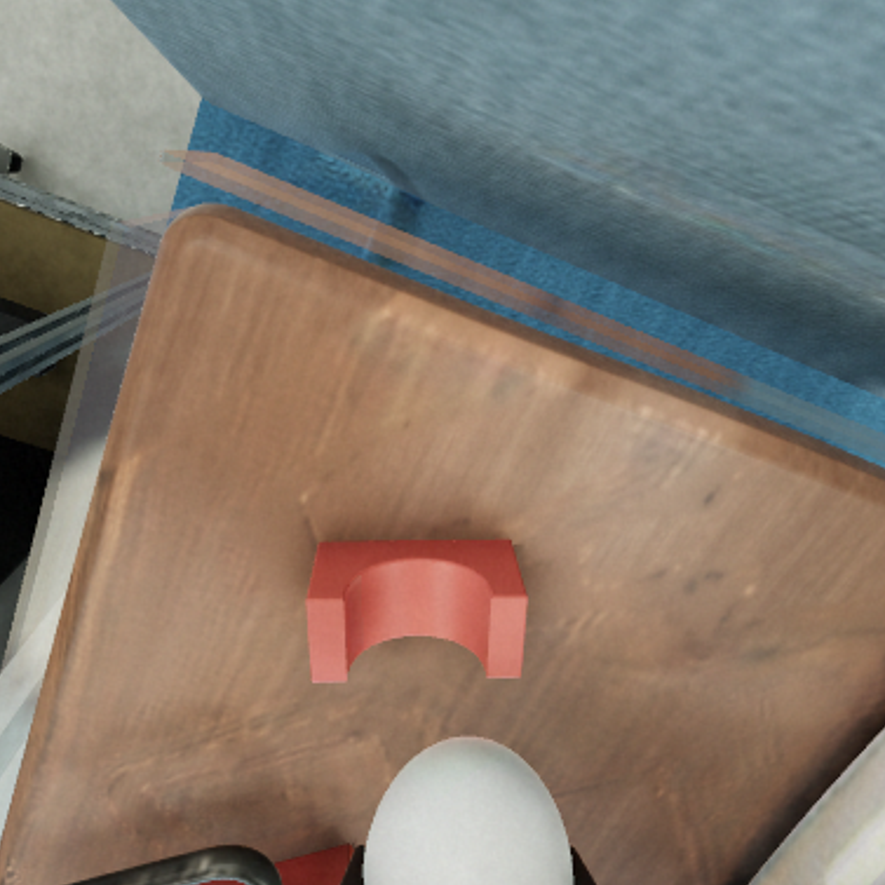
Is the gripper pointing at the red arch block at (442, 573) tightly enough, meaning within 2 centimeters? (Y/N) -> N
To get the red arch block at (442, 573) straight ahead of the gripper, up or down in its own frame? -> up
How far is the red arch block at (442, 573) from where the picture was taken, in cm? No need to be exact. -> about 18 centimeters
